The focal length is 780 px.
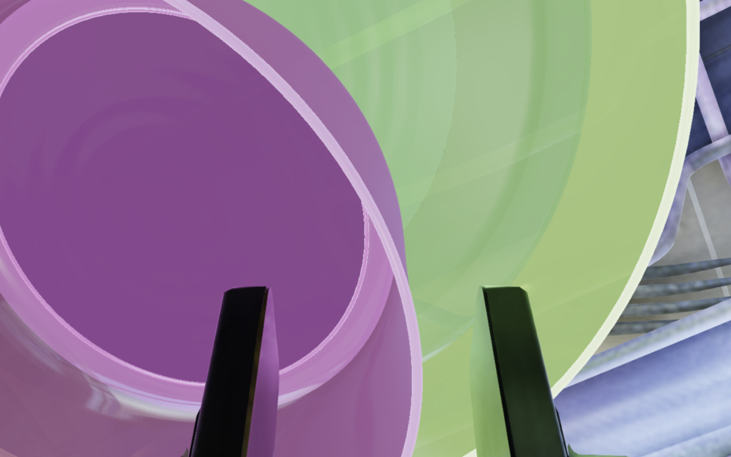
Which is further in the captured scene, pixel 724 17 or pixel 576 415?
pixel 724 17

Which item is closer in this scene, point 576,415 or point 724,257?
point 576,415

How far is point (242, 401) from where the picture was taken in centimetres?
9.4

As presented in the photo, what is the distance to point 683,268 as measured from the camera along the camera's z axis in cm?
22.0

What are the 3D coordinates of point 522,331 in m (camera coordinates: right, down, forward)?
(0.021, 0.014, 0.103)

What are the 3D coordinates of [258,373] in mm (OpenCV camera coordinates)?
(-14, 18, 98)

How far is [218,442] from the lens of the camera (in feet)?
0.294

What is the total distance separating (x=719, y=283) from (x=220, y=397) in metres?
0.170

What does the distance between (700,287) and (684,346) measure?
6.7 cm

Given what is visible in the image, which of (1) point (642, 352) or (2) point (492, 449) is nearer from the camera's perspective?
(2) point (492, 449)

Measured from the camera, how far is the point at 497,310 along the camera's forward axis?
105mm

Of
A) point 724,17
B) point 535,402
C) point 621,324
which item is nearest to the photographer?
point 535,402

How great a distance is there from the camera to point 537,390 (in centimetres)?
9.5

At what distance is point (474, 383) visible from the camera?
0.117 metres

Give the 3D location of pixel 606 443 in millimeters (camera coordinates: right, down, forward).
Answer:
(45, 41, 146)

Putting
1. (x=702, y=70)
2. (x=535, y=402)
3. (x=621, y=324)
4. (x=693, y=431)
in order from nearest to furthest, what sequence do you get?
(x=535, y=402)
(x=693, y=431)
(x=702, y=70)
(x=621, y=324)

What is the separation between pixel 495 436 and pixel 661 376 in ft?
0.238

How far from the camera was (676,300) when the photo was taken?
25.2cm

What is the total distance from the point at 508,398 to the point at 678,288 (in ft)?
0.489

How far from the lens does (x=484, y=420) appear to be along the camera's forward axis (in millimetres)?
106

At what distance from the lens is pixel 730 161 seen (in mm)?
176
